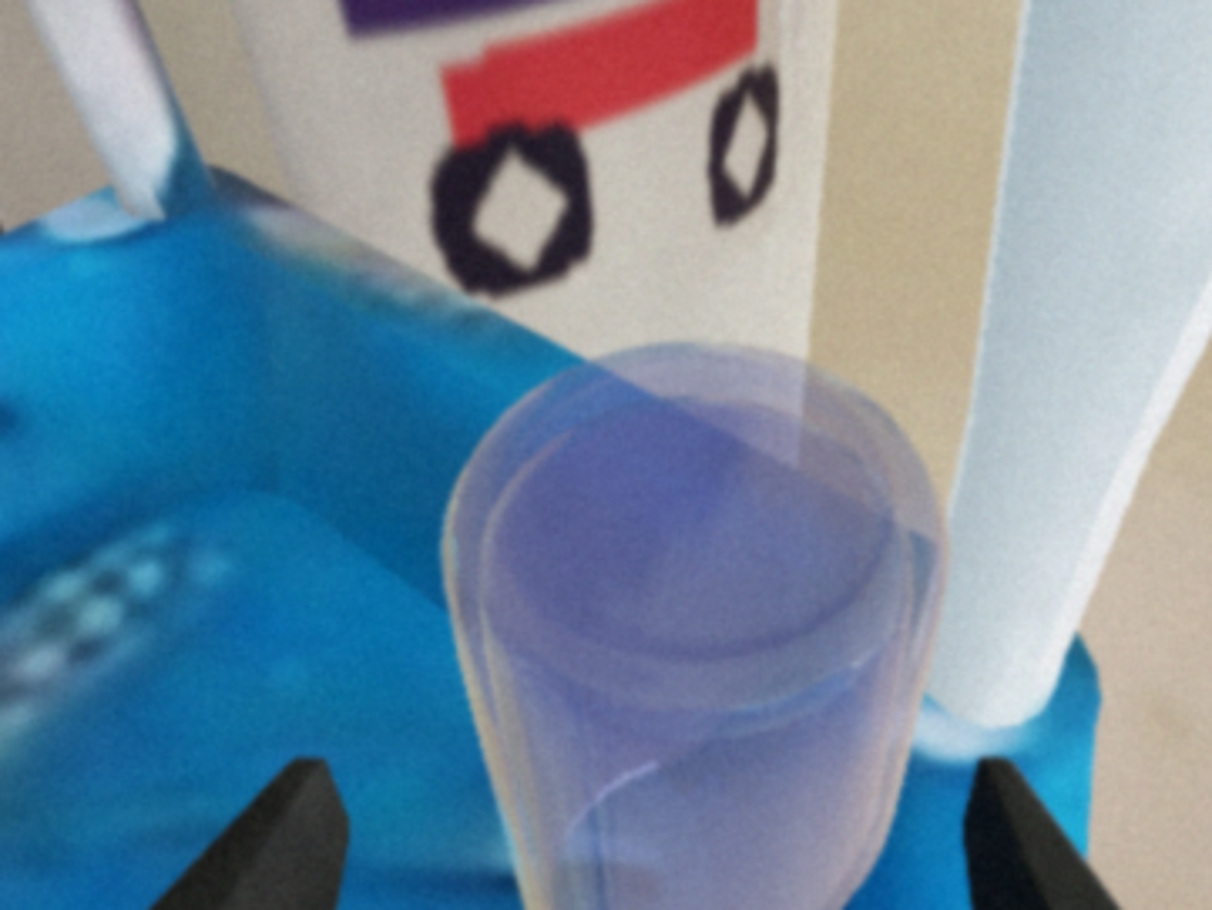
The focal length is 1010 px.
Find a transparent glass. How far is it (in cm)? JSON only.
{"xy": [696, 700], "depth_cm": 10.3}
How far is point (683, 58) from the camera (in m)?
0.353
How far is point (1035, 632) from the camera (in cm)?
15.2
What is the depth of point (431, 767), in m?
0.239
